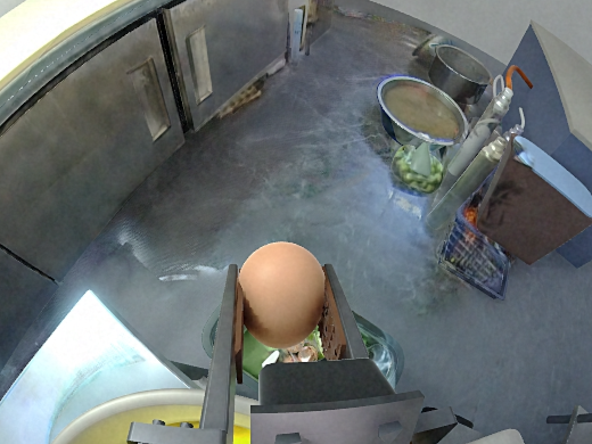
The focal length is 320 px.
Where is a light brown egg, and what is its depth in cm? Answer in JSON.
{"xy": [273, 289], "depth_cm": 12.2}
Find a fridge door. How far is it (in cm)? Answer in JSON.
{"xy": [220, 16], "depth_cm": 93.9}
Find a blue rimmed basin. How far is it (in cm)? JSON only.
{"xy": [411, 101], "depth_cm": 136.2}
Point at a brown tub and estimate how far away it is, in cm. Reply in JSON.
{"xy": [539, 219], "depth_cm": 90.4}
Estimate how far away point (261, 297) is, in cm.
12.4
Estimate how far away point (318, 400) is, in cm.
4.4
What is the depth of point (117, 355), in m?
0.265
